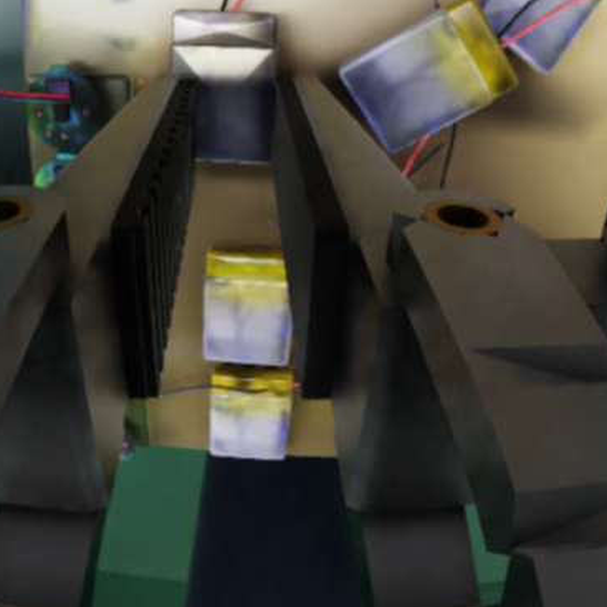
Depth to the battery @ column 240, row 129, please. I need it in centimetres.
10.9 centimetres

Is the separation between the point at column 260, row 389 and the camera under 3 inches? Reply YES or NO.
NO

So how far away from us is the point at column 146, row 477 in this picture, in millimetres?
1348 millimetres

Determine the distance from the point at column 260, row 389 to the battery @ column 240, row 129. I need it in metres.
0.064 metres

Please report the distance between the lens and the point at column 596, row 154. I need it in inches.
4.7 inches

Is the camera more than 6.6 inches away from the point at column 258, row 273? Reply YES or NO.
NO

